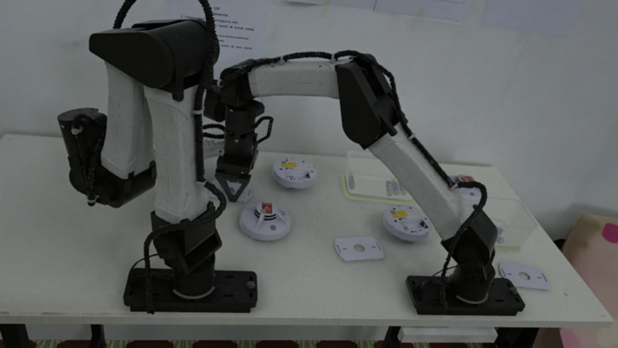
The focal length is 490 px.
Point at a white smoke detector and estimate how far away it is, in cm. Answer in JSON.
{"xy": [296, 173], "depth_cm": 107.0}
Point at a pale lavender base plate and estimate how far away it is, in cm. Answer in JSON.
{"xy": [373, 249], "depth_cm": 94.2}
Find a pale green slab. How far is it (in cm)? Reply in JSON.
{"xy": [372, 199], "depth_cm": 108.1}
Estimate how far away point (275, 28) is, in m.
1.055
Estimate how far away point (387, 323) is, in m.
0.816
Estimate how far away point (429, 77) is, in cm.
116.1
